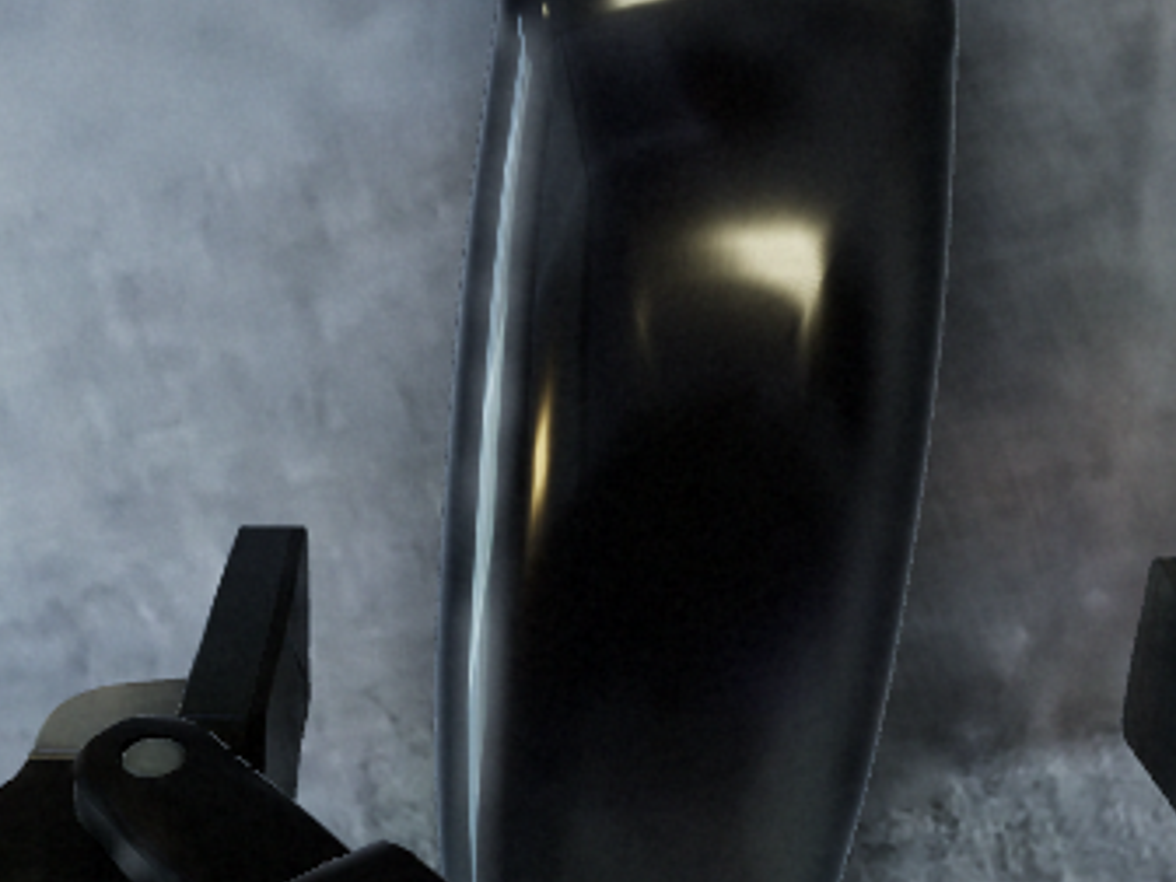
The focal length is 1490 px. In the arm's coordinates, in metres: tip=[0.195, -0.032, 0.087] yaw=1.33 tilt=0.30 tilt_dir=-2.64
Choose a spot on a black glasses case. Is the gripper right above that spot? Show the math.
Black glasses case: pixel (687, 733)
Going straight down, the gripper lands at: (703, 518)
Gap right in the image ≈ -0.001 m
Gap up in the image ≈ -0.031 m
Image right, in the arm's axes = (cos(yaw), sin(yaw)) = (cos(1.33), sin(1.33)) = (0.238, 0.971)
Image up, in the arm's axes = (-sin(yaw), cos(yaw)) = (-0.971, 0.238)
Move = gap right × image right + gap up × image up = -0.001 × (0.238, 0.971) + (-0.031) × (-0.971, 0.238) = (0.030, -0.008) m
New position = tip + move = (0.195, -0.032) + (0.030, -0.008) = (0.225, -0.040) m
Length of the move = √(0.030² + (-0.008)²) = 0.031 m
Lined up (within 0.02 m)? 0.031 ≥ 0.02, so no
